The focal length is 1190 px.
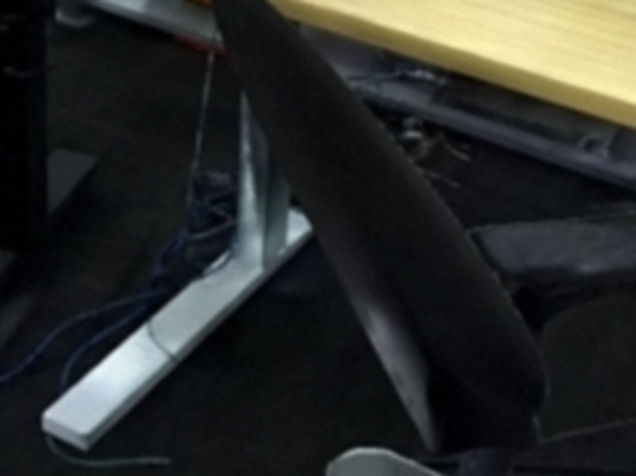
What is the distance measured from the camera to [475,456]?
1033 millimetres

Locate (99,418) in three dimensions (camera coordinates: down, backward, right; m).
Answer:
(0.250, -1.715, -0.302)

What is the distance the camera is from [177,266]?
81.19 inches

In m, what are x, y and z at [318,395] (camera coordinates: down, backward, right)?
(0.235, -1.824, 0.002)

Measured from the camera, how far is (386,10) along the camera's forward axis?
110.4 cm

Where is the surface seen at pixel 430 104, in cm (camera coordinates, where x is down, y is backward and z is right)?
(-28.3, -249.2, 23.9)

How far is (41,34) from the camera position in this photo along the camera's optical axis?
1784mm

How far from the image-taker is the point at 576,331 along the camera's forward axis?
1978 millimetres

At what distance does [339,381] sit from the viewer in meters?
1.85

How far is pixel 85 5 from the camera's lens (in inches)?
113.07

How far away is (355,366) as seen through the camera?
1.88 m

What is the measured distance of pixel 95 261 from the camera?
2.06m

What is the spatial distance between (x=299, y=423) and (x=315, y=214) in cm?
95.2
